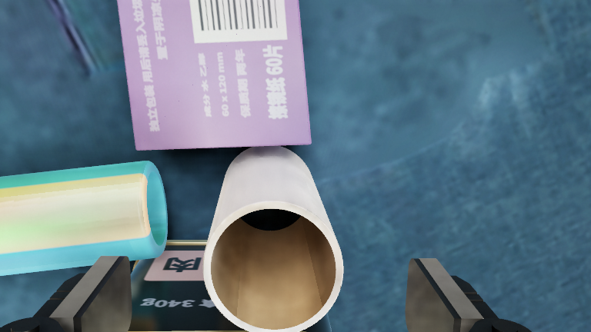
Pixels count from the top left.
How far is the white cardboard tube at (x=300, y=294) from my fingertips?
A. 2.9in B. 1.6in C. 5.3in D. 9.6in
B

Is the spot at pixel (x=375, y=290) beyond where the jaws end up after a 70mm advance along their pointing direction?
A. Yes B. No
A

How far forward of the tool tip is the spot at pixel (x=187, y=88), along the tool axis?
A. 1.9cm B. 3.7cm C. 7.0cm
C

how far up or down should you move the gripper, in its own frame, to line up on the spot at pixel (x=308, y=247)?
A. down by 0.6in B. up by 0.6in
A

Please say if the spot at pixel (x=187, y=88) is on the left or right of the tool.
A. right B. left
B

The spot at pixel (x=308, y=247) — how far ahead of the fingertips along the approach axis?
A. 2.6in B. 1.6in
A

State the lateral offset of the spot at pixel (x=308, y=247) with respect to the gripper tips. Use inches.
right by 0.6in

